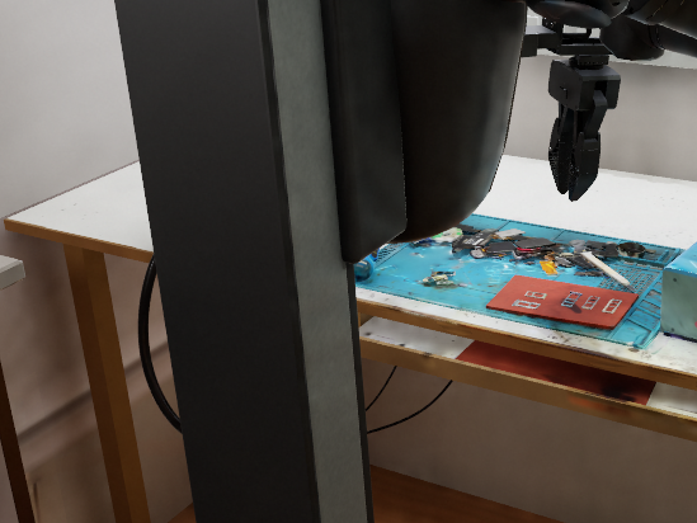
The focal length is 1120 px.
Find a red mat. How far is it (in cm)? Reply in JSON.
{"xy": [503, 302], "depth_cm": 146.9}
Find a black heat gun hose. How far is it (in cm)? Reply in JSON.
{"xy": [163, 401], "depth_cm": 166.4}
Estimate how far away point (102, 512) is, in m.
2.159
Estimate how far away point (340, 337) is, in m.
0.969
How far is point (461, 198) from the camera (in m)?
1.037
